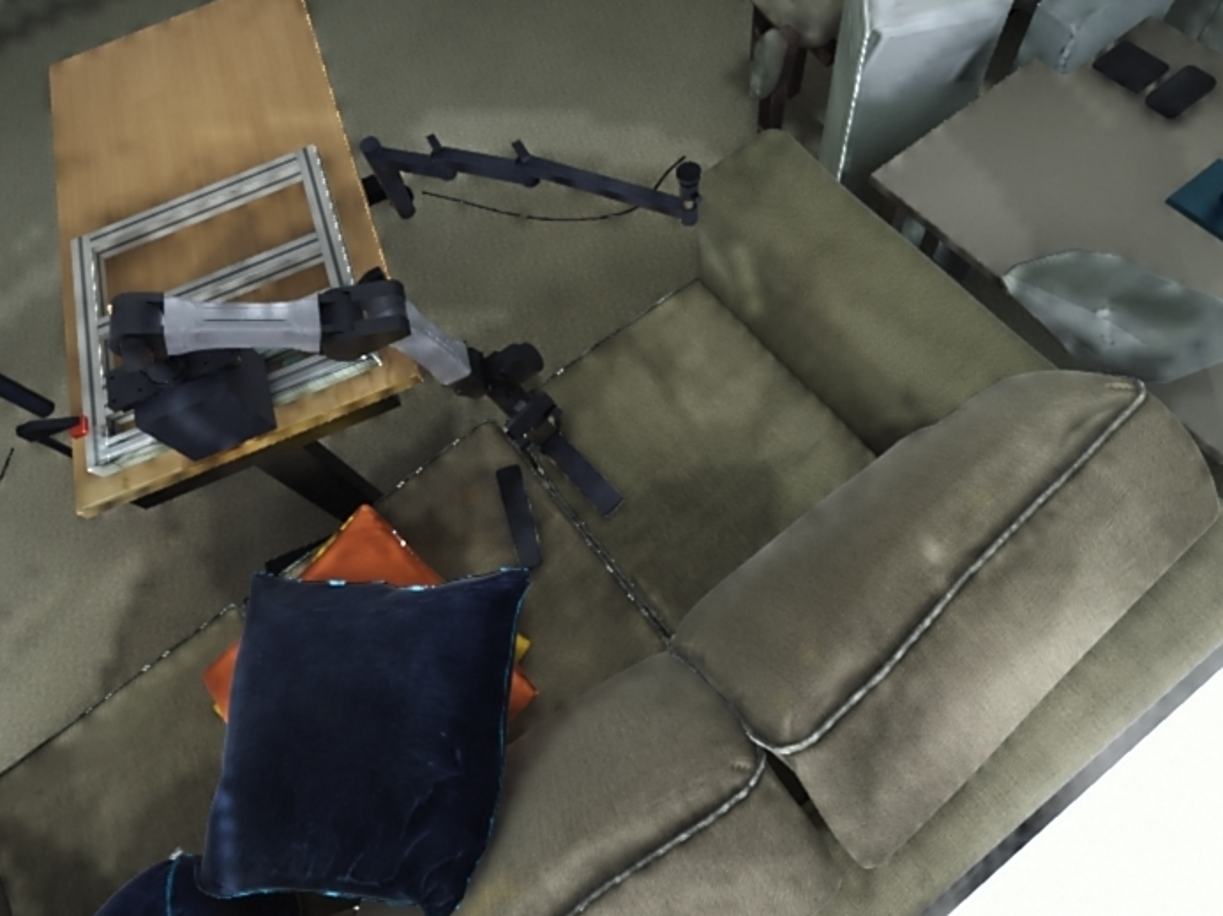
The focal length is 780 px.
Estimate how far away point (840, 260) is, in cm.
124.9
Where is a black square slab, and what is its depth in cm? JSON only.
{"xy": [1137, 66], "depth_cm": 137.2}
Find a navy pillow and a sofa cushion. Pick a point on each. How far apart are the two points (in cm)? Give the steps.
Navy pillow: at (382, 690), depth: about 99.9 cm
Sofa cushion: at (980, 498), depth: about 92.8 cm
Difference in the image plane: about 77.1 cm
Depth difference = 99.9 - 92.8 = 7.1 cm
Straight-line distance = sqrt(difference in the image plane^2 + depth difference^2) = sqrt(77.1^2 + 7.1^2) = 77.4 cm
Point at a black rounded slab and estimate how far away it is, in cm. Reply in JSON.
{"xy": [1185, 94], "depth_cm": 131.3}
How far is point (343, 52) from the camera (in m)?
2.77
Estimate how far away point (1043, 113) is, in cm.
138.2
